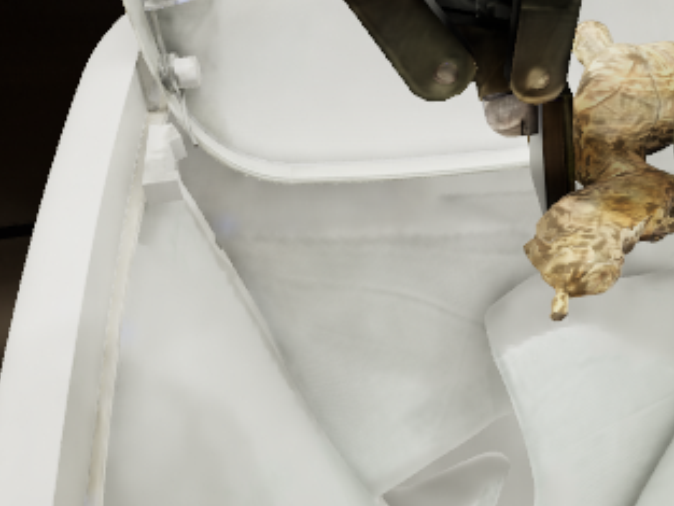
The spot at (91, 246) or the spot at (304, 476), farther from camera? spot at (304, 476)
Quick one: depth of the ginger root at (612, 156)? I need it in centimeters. 24.1
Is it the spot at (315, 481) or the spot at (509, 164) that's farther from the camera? spot at (315, 481)
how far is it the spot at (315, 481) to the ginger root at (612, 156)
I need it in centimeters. 27.1
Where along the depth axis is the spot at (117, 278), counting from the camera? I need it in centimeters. 33.8
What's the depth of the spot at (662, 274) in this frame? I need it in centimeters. 49.8
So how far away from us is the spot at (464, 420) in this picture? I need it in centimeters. 53.0
